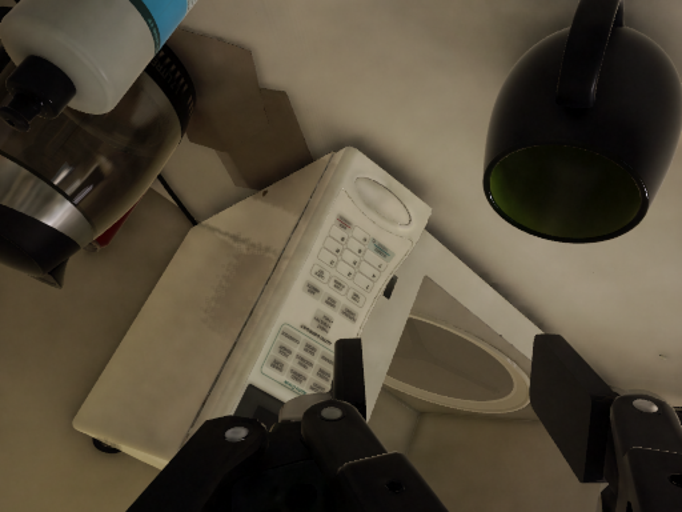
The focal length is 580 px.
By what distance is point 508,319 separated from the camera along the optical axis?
633 mm

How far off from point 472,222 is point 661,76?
0.275 metres

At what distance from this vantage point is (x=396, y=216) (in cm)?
51.5

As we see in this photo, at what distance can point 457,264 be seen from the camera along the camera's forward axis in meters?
0.599

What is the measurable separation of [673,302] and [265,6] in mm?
453

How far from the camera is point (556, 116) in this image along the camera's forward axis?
0.964ft

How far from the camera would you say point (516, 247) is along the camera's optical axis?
0.574m

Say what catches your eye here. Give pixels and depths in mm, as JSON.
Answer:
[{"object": "black mug", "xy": [548, 147], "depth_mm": 395}, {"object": "brown cardboard", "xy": [213, 80], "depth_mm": 534}]

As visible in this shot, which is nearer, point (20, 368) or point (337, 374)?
point (337, 374)

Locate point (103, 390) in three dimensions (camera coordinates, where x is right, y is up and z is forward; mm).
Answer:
(-269, -152, 654)

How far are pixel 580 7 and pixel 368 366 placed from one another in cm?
33.4

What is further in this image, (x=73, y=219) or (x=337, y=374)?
(x=73, y=219)

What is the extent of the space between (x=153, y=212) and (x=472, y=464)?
0.580 meters

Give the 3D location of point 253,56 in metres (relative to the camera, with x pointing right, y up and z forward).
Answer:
(-0.074, 0.169, 0.491)

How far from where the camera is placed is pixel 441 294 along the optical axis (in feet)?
1.938

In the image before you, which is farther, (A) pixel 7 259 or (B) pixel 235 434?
(A) pixel 7 259

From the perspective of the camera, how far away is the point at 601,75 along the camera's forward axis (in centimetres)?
29.6

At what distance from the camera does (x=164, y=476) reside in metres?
0.096
